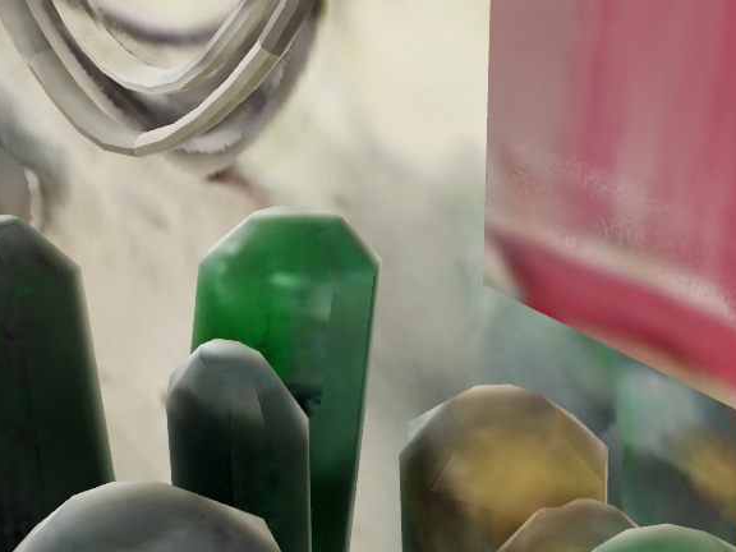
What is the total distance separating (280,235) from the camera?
1.339ft

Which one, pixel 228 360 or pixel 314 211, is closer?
pixel 228 360

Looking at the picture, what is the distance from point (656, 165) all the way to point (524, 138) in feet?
0.086

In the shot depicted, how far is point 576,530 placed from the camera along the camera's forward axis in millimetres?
372

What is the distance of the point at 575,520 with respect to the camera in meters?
0.375

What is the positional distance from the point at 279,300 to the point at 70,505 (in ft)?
0.226

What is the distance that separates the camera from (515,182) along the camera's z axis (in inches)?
15.64

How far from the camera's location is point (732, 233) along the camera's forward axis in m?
0.367

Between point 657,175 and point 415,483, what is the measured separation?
0.057 m

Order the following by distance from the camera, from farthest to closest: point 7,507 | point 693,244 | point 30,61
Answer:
point 30,61, point 7,507, point 693,244

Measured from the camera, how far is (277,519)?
385 mm

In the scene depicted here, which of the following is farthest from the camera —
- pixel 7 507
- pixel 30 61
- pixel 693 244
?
pixel 30 61

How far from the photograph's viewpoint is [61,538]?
33.8cm

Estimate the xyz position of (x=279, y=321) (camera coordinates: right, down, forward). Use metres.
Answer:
(-0.014, 0.007, 0.404)

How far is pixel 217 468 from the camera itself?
0.381 m

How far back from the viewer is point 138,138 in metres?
0.505

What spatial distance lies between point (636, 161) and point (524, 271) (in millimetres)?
31

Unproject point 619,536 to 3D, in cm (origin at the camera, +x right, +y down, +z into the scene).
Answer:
(3.1, 3.2, 32.7)

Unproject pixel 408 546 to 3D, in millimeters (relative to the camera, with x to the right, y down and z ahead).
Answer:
(6, 40, 394)

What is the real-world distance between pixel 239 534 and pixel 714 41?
0.093 m

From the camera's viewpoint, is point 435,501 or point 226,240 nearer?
point 435,501

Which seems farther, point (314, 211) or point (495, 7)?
point (314, 211)
